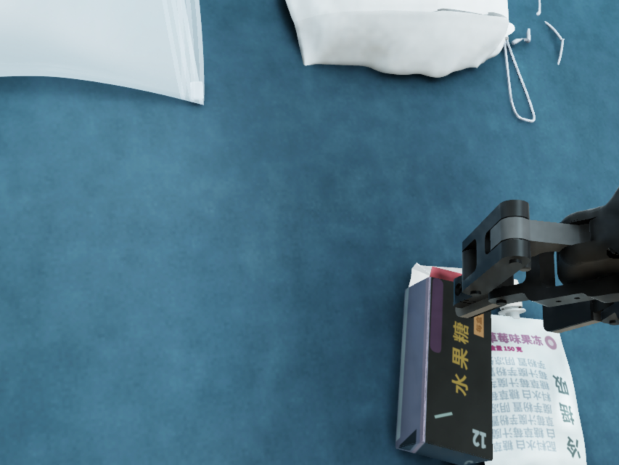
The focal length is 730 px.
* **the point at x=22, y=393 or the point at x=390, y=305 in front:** point at x=22, y=393
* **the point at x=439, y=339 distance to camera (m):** 0.481
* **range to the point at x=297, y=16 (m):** 0.550
